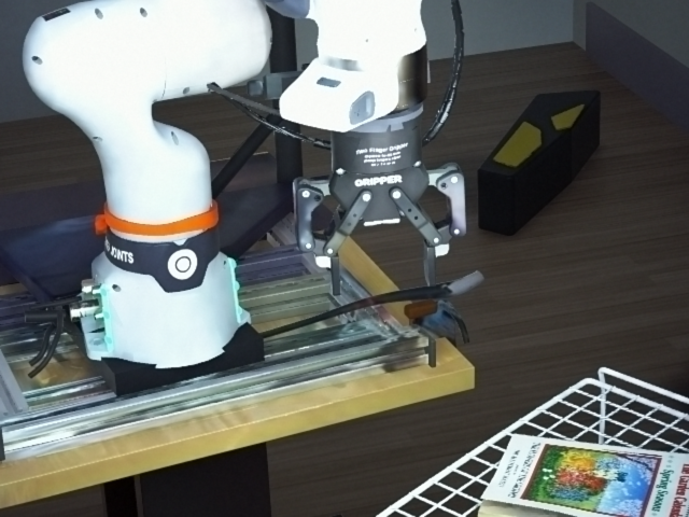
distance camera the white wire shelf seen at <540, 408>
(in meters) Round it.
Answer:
1.7
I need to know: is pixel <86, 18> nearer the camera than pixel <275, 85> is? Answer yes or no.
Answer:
no
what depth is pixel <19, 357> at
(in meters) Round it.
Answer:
2.0
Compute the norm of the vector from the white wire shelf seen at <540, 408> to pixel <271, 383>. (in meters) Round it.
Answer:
0.4
